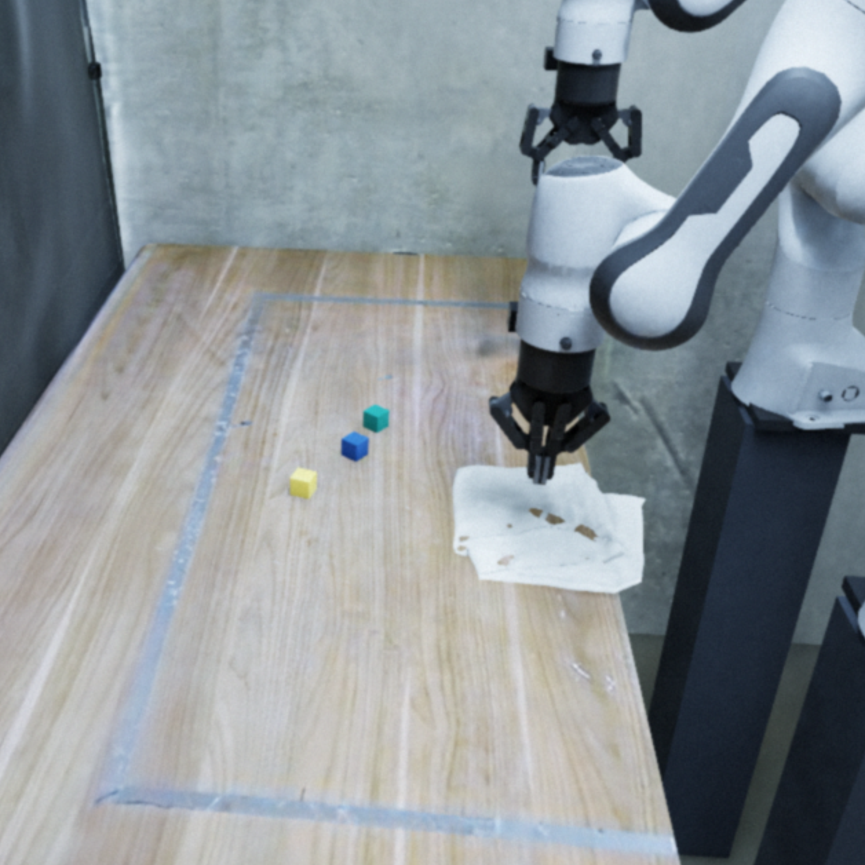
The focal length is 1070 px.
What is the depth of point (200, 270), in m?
1.889
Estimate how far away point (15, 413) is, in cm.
140.8
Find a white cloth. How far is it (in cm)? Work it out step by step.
Location: (510, 491)
Endpoints: (454, 525), (643, 529)
Size in pixels = sqrt((643 - 454)**2 + (529 - 525)**2) = 189 px
Real size ~ 21.5 cm
Distance = focal length * real size / size in pixels = 1070 * 21.5 / 189 = 121.7 cm
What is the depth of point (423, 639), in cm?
105.9
